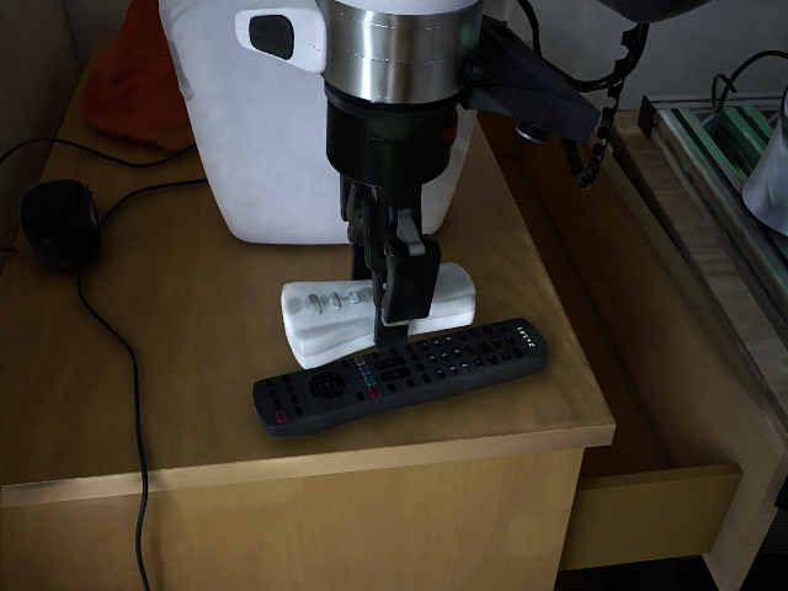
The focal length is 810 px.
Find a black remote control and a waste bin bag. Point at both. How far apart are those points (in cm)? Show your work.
Black remote control: pixel (307, 402), depth ≈ 55.1 cm
Waste bin bag: pixel (176, 8), depth ≈ 56.9 cm
Gap in the image plane ≈ 28.8 cm
Depth gap = 56.9 - 55.1 = 1.8 cm
Total distance = √(gap in the image plane² + depth gap²) = √(28.8² + 1.8²) = 28.9 cm
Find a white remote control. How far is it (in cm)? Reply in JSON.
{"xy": [319, 319], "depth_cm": 53.0}
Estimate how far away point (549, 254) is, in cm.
109.7
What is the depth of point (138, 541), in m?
0.547
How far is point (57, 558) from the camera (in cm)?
58.2
